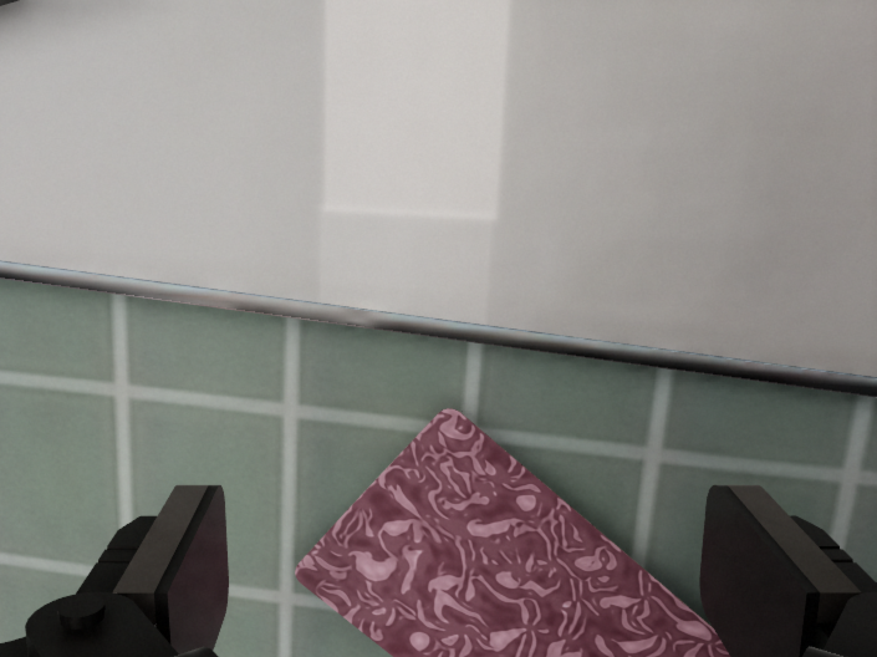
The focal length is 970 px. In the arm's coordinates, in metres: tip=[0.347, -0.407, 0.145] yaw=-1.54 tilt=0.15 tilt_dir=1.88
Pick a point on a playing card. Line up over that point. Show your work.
Playing card: pixel (426, 561)
Going straight down, the gripper lands at: (483, 425)
Error right in the picture ≈ -0.012 m
Error up in the picture ≈ -0.033 m
Picture right, in the arm's axes = (cos(yaw), sin(yaw)) = (cos(-1.54), sin(-1.54)) = (0.031, -1.000)
Picture up, in the arm's axes = (-sin(yaw), cos(yaw)) = (1.000, 0.031)
Move = error right * picture right + error up * picture up = -0.012 * (0.031, -1.000) + (-0.033) * (1.000, 0.031) = (-0.033, 0.011) m
Target = tip + move = (0.347, -0.407) + (-0.033, 0.011) = (0.314, -0.396) m
Distance to move = sqrt((-0.033)^2 + 0.011^2) = 0.035 m
Lined up before moving (within 0.02 m)? 0.035 >= 0.02, so no
